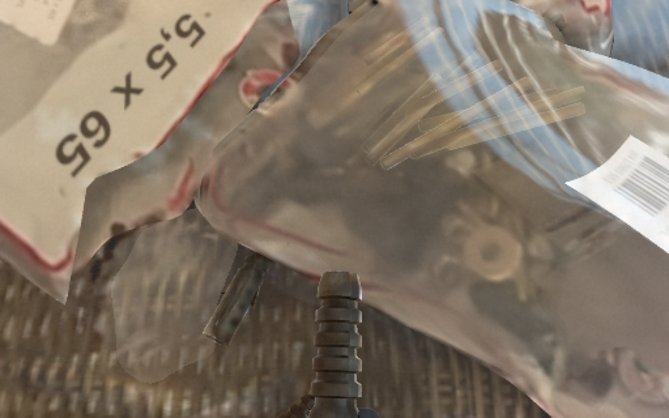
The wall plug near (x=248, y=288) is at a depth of 21 cm.
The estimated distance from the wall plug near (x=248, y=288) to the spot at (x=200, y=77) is 7 cm.
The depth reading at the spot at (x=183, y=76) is 20 cm.
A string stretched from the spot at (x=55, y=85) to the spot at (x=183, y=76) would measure 4 cm.
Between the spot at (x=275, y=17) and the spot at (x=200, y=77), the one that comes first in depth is the spot at (x=200, y=77).
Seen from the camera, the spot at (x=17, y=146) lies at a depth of 20 cm.
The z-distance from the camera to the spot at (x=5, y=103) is 21 cm.
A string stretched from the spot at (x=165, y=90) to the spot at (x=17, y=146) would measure 5 cm.
